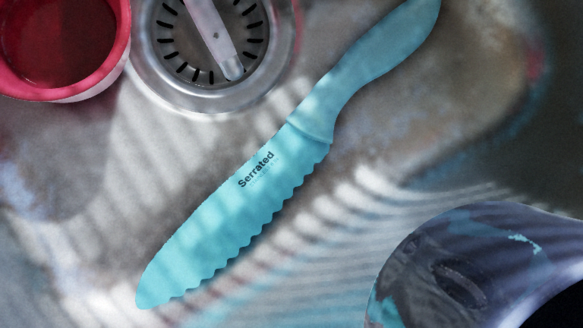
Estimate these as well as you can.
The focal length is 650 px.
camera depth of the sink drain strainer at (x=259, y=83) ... 17.0 inches
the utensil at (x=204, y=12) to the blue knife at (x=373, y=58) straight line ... 4.5 inches
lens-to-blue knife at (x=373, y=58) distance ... 16.5 inches
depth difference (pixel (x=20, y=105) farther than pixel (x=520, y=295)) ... 11.1 inches
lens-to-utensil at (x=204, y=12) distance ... 16.6 inches
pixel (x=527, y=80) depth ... 16.7 inches
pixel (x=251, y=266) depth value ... 16.4 inches
